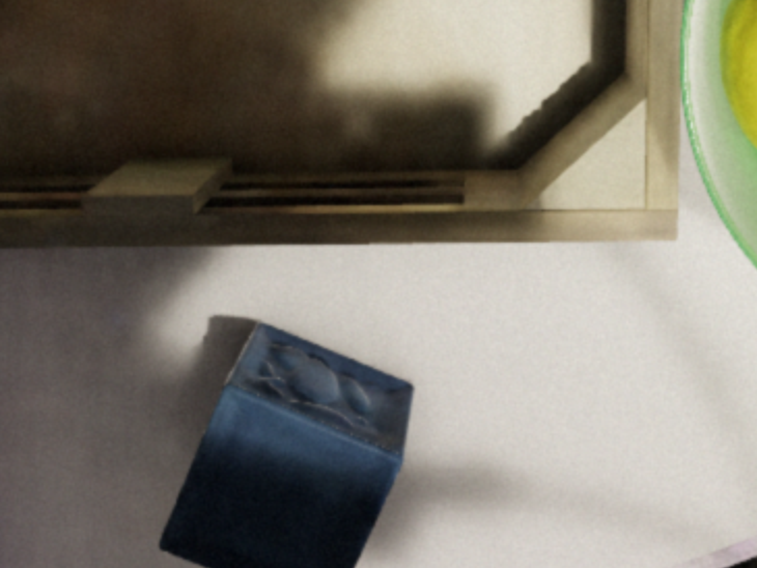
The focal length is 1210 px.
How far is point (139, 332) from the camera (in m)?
0.384
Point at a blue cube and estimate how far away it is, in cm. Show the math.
Pixel: (297, 403)
Edges: (203, 432), (383, 507)
Size in pixels = √((383 − 203)² + (507 − 432)²) = 195 px
Actual size ≈ 5.4 cm
Distance = focal length × actual size / size in pixels = 1210 × 5.4 / 195 = 33.5 cm
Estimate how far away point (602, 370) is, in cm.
38.4
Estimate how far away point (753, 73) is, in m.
0.312
